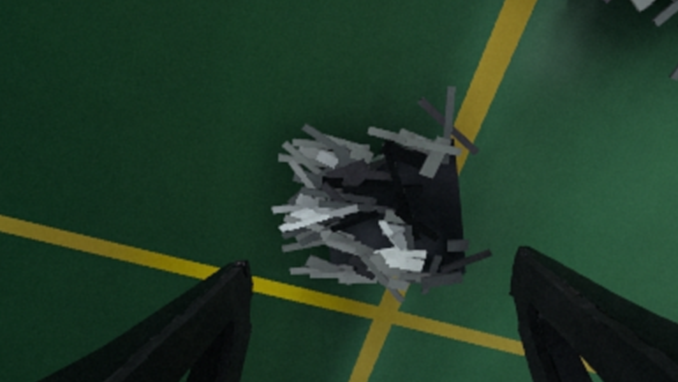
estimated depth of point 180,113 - 12.8 centimetres
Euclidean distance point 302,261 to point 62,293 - 10.9 centimetres
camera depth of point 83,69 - 12.3 centimetres
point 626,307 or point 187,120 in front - point 626,307
